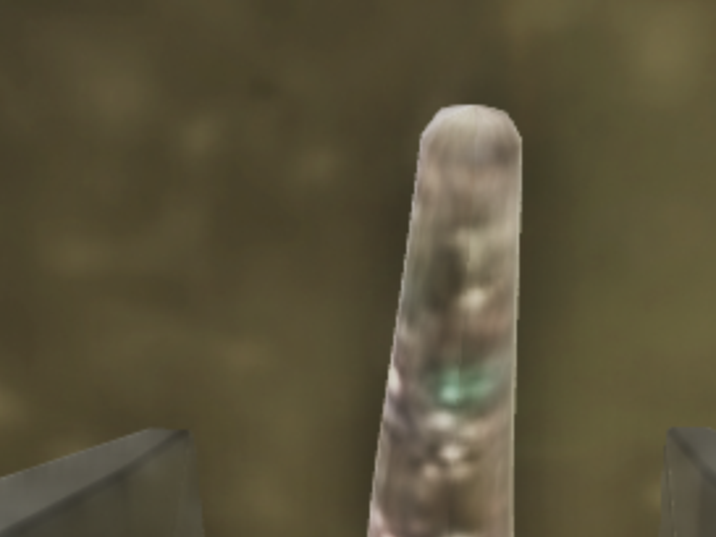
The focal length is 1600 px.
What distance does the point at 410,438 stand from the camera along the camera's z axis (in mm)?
104

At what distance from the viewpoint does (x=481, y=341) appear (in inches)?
3.96

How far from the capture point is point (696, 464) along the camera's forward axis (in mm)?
80

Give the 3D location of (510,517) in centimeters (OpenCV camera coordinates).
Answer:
(1.1, 1.7, 11.0)

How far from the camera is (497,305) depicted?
10.0 centimetres

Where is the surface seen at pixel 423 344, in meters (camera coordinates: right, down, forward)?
(0.004, 0.005, 0.101)

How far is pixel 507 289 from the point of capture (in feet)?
0.329

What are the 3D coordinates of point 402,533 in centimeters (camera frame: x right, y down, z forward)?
(0.3, 1.8, 10.7)

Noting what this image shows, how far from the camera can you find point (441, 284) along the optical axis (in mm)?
99

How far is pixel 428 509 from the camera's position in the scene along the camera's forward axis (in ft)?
0.347

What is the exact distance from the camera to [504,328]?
0.333ft

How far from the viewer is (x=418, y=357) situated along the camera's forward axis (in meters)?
0.102
